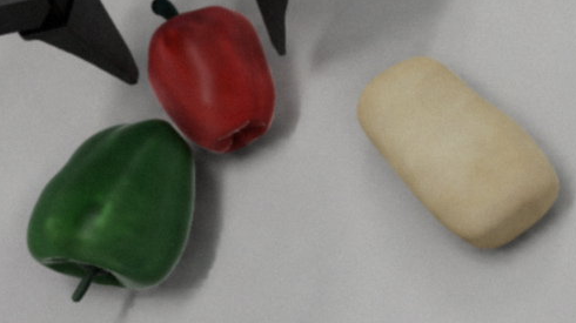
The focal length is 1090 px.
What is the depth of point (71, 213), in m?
0.55
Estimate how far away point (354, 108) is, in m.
0.61
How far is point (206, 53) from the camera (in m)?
0.59
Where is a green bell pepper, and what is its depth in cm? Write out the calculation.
Location: (91, 233)
Opposite edges: (58, 272), (190, 148)
Size in the image = √((190 - 58)² + (272 - 148)²) = 181 px
True size ≈ 9.6 cm
Distance from the camera = focal length × true size / size in the image = 1090 × 9.6 / 181 = 57.8 cm
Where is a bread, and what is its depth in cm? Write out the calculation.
Location: (473, 189)
Opposite edges: (379, 74), (531, 225)
Size in the image = √((531 - 379)² + (225 - 74)²) = 214 px
True size ≈ 10.9 cm
Distance from the camera = focal length × true size / size in the image = 1090 × 10.9 / 214 = 55.5 cm
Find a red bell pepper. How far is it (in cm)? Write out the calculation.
Location: (213, 52)
Opposite edges: (206, 148), (217, 6)
Size in the image = √((217 - 206)² + (148 - 6)²) = 142 px
True size ≈ 7.9 cm
Distance from the camera = focal length × true size / size in the image = 1090 × 7.9 / 142 = 60.6 cm
